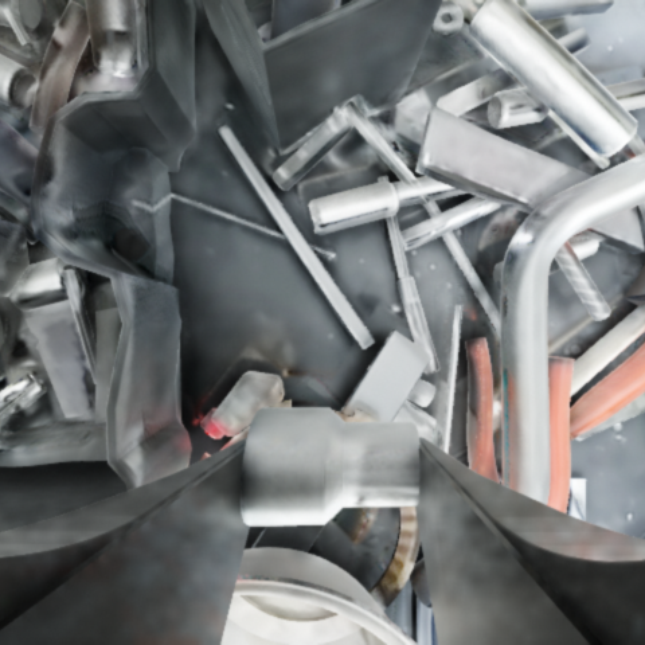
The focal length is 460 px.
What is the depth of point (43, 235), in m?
0.158
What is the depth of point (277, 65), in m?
0.175
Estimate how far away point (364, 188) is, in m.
0.249
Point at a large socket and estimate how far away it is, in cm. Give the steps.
Position in the image: (300, 466)
Endpoints: (242, 466), (419, 466)
Apparent span = 419 - 242 = 177 px
Physical span ≈ 4.1 cm
Depth = focal length × physical span / apparent span = 460 × 4.1 / 177 = 10.7 cm
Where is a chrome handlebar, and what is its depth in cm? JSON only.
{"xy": [544, 235], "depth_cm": 22.1}
